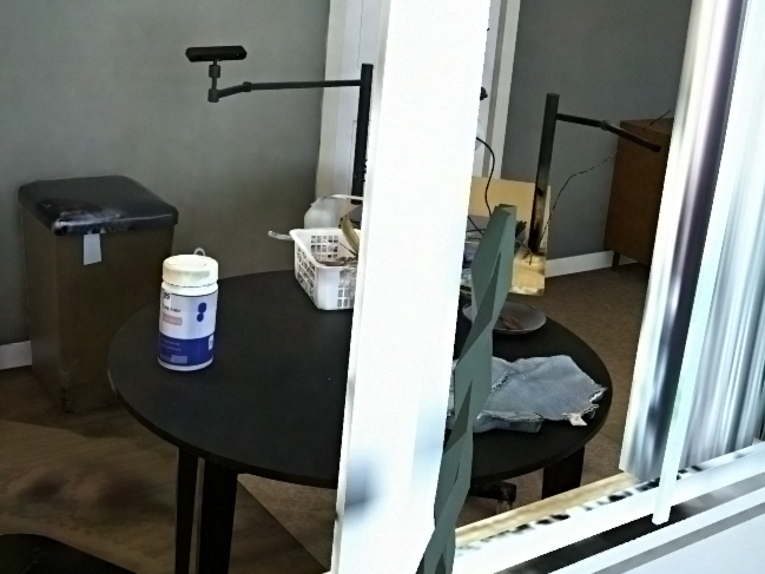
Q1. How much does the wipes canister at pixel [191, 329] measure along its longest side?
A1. around 18cm

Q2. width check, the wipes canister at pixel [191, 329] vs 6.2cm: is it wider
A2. yes

